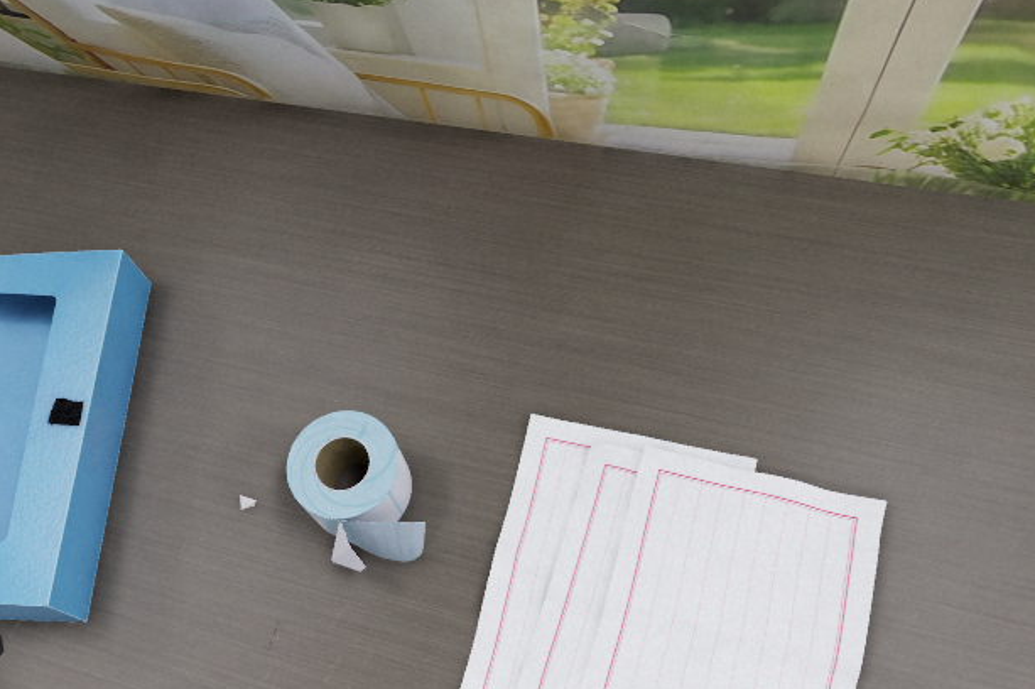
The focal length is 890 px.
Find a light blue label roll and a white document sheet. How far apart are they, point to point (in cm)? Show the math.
Light blue label roll: pixel (319, 451), depth ≈ 67.7 cm
White document sheet: pixel (698, 672), depth ≈ 62.4 cm
Difference across the image ≈ 31.3 cm
Depth difference = 67.7 - 62.4 = 5.3 cm
Straight-line distance = √(difference across the image² + depth difference²) = √(31.3² + 5.3²) = 31.7 cm
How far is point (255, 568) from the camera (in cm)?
71.2
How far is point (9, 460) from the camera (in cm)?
78.3
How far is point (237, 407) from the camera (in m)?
0.771
